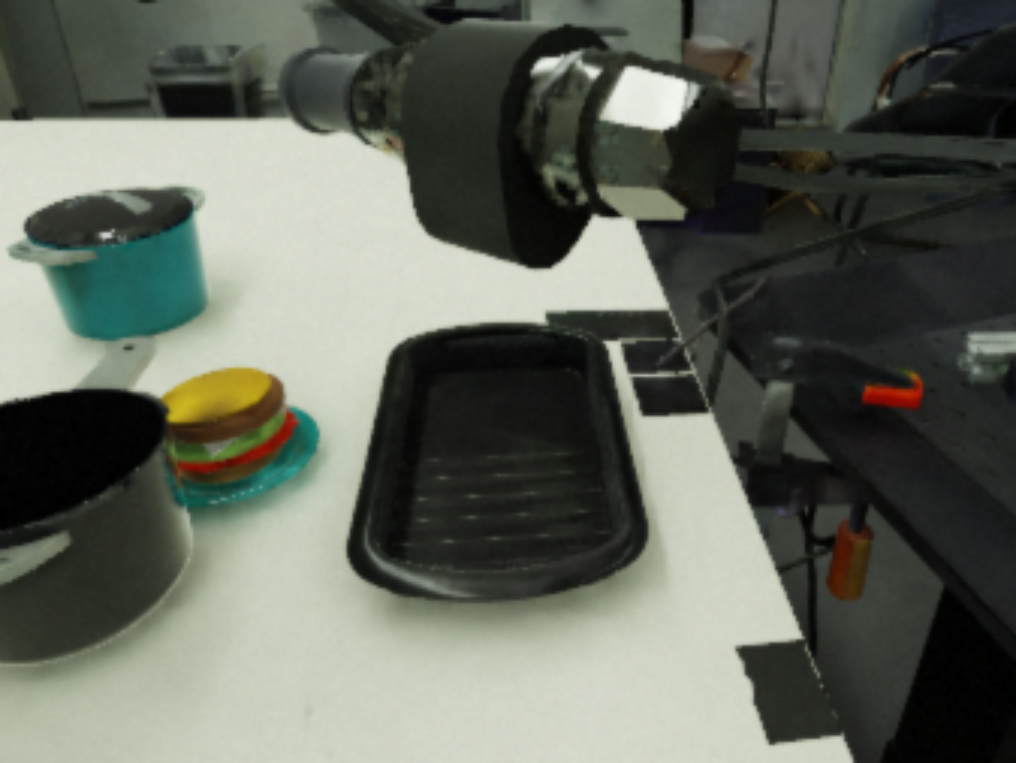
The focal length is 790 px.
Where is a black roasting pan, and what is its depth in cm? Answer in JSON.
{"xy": [547, 447], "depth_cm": 51.0}
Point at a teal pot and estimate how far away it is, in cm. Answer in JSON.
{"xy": [173, 278], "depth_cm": 61.1}
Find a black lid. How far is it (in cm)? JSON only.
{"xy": [113, 206], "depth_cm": 61.0}
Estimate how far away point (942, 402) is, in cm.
51.1
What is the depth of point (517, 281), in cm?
72.0
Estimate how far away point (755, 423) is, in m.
1.849
